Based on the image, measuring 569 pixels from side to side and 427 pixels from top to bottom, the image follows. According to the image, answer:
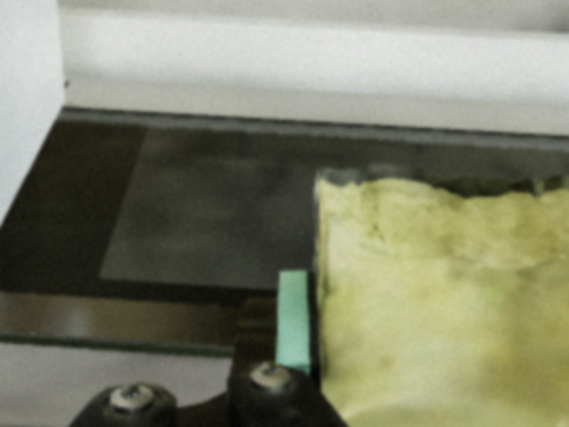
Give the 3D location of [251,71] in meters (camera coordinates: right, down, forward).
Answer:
(-0.025, -0.103, 0.646)

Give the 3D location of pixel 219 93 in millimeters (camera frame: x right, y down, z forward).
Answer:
(-46, -85, 623)

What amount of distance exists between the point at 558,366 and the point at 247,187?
37.7cm

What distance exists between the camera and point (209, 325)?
0.413 meters

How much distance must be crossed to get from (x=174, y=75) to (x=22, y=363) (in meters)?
0.388

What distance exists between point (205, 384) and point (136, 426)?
178mm

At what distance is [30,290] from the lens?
42.9 cm

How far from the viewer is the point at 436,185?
15.6 centimetres

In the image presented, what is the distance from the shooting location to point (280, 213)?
1.641 feet

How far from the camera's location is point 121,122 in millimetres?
582

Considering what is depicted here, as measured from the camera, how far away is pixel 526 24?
1015 millimetres

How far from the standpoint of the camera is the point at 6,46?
350 mm

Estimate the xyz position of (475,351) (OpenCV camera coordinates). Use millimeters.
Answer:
(32, 23, 154)

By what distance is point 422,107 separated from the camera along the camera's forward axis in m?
0.621

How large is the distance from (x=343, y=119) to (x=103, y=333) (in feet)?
0.852

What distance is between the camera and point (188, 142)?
1.850 ft
